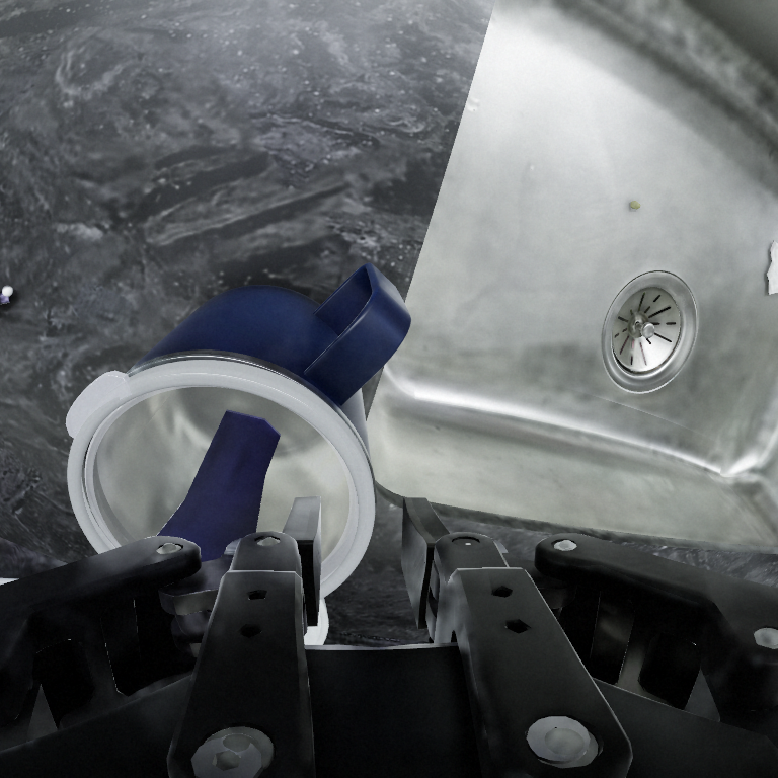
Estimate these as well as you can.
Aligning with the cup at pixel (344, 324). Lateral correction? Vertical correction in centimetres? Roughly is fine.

left by 0 centimetres / up by 6 centimetres

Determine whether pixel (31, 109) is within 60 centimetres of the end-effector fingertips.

yes

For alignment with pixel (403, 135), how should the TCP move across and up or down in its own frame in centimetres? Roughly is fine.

right by 2 centimetres / up by 14 centimetres

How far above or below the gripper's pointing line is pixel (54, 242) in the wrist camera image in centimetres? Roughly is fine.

up by 11 centimetres

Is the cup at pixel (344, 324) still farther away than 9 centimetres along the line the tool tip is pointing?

no

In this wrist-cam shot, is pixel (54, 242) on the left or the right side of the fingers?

left

